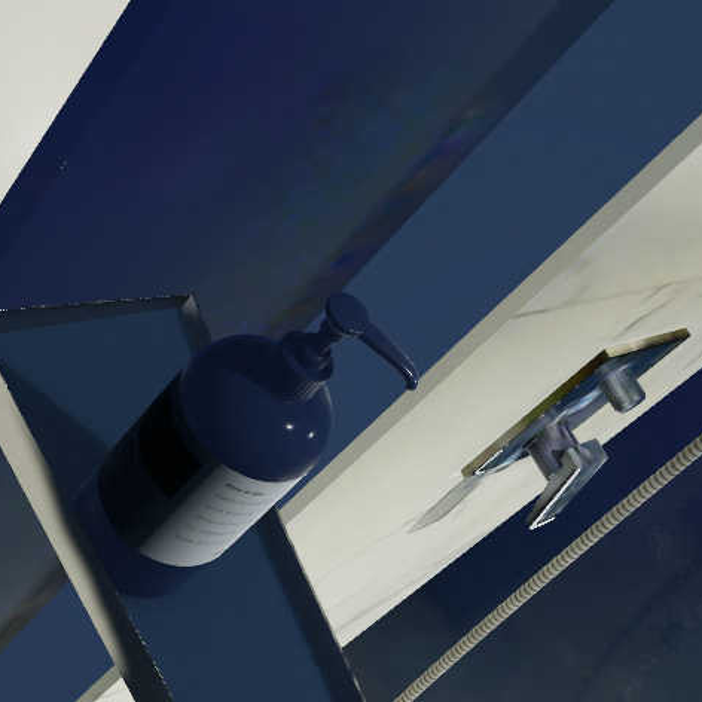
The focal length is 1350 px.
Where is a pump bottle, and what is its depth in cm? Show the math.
Location: (182, 504)
Edges: (144, 411), (254, 521)
Span in the image = sqrt((254 - 144)**2 + (521 - 411)**2) = 156 px
True span ~ 7.0 cm
Distance = focal length * true span / span in the image = 1350 * 7.0 / 156 = 60.6 cm
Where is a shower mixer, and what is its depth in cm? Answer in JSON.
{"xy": [585, 399], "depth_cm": 108.3}
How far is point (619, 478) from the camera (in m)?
1.735
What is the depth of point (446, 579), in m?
1.951
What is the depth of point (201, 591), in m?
0.683
